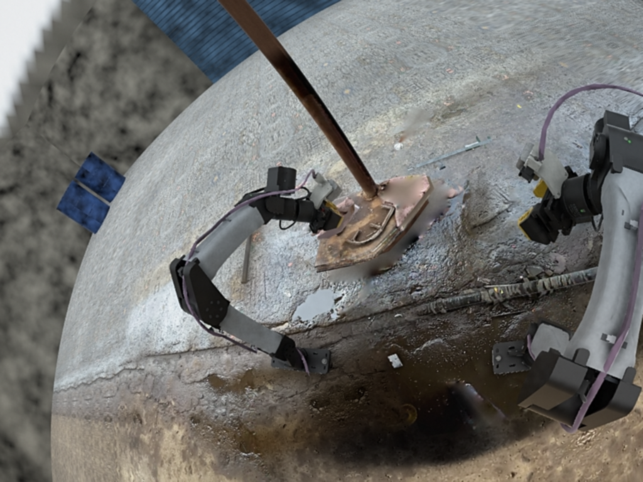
Length of the straight line joining the rusty brown base plate at (394, 221) and the dark wrapped pipe at (529, 289)?
Answer:
396mm
Estimate depth: the rusty brown base plate at (394, 221).
Answer:
725mm
Say how far the spot at (589, 185) is from the silver vernier caliper at (479, 144).
Answer:
658mm
